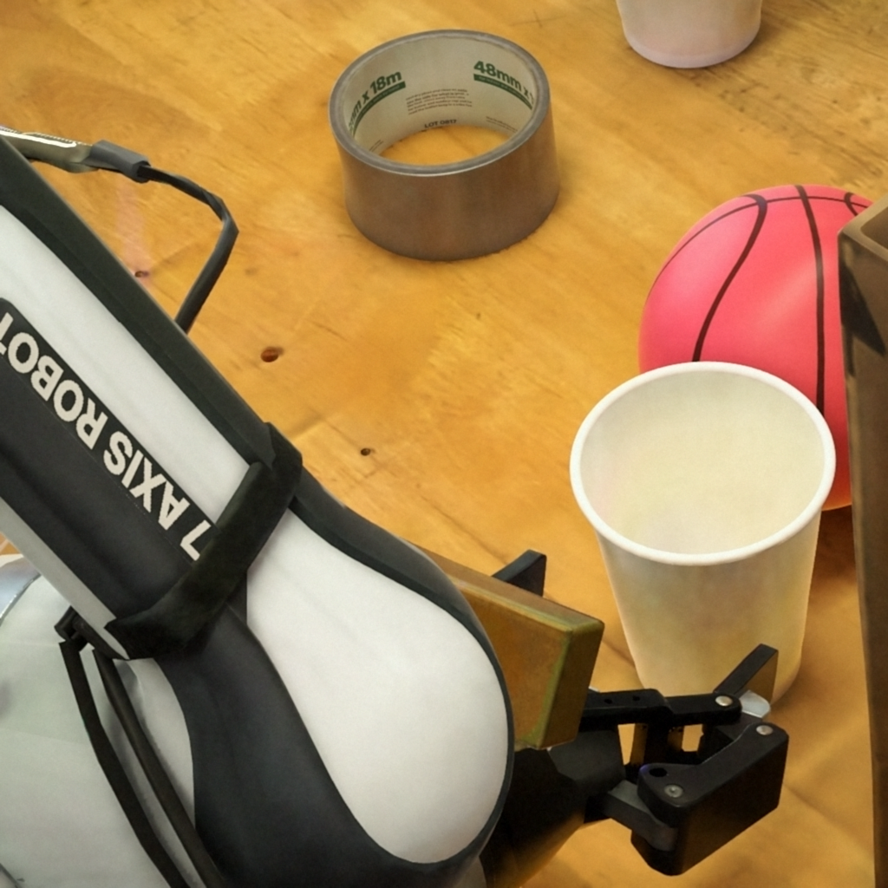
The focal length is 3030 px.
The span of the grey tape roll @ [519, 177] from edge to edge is 9 centimeters.
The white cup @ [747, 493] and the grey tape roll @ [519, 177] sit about 21 centimeters from each other.
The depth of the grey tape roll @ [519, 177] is 122 centimeters.
